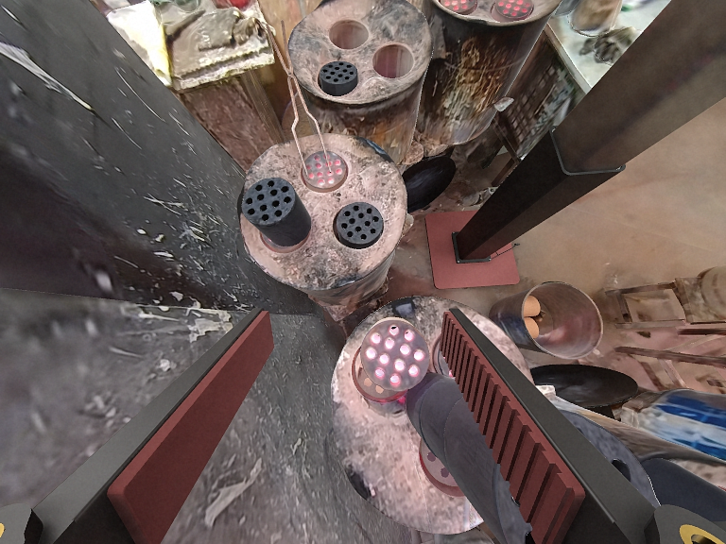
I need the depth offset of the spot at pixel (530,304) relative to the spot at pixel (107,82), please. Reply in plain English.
The spot at pixel (530,304) sits 66.2 centimeters further back.
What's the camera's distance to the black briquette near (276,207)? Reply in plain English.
Depth: 39.5 centimeters.
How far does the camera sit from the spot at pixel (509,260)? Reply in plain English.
Maybe 127.9 centimeters.
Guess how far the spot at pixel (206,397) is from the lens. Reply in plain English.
That's 6.4 centimeters.
